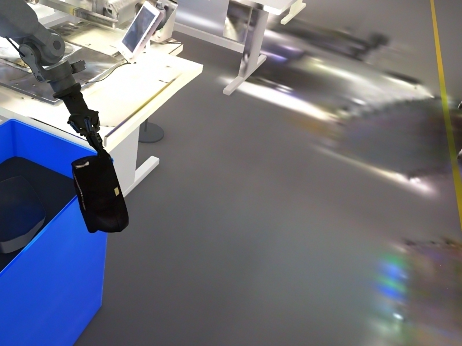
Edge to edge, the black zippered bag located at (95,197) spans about 0.4 feet.
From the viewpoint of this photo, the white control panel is 6.4 feet away.
